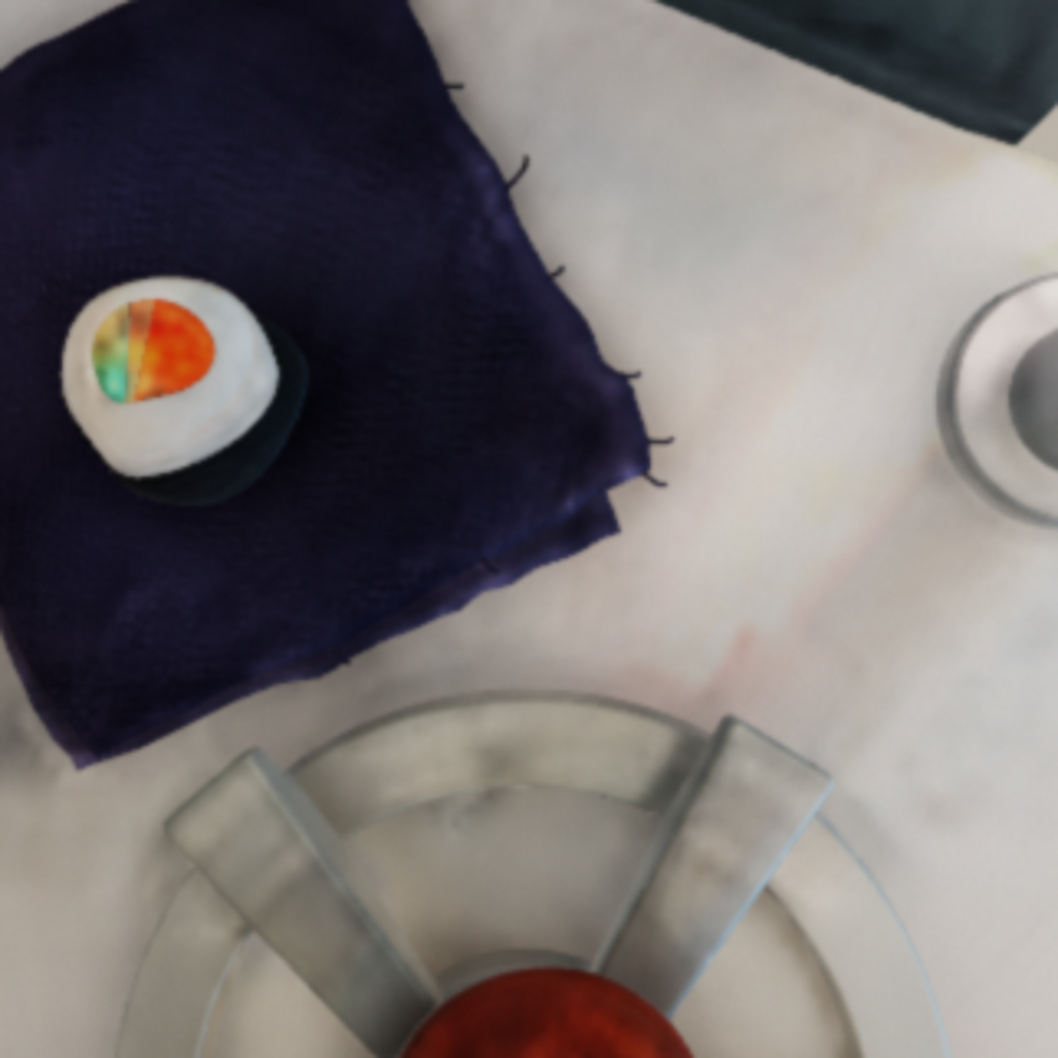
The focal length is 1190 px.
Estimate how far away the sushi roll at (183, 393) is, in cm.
17.0
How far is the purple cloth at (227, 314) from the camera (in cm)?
19.7
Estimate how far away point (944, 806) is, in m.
0.189
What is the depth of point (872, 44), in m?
0.192
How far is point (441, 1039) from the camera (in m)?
0.156
